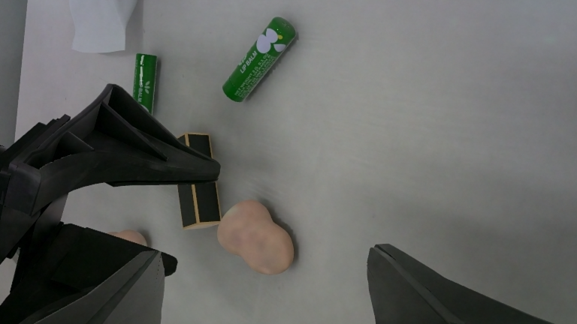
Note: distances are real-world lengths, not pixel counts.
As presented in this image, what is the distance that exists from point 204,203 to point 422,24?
213mm

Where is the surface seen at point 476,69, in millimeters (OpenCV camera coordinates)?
(94, -47, 268)

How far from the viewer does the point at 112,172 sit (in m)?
0.264

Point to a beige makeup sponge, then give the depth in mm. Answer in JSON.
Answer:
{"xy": [258, 243], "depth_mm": 344}

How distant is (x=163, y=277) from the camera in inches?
5.89

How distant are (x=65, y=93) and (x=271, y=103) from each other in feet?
1.277

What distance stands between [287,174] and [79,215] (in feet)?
1.184

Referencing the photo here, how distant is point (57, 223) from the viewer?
0.344 meters

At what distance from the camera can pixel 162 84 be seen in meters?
0.492

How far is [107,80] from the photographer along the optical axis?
577 mm

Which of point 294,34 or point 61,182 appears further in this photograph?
point 294,34

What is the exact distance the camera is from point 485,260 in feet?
0.863

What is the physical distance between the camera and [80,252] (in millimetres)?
331

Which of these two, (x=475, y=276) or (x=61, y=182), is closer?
(x=61, y=182)

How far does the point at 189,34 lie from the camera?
1.511 ft

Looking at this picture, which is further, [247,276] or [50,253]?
[247,276]

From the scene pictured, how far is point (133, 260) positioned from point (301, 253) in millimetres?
231

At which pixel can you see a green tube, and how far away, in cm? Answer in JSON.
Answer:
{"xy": [236, 93], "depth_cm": 38.6}

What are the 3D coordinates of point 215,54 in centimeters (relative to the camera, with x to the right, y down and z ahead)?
(-5.9, -8.7, 43.2)
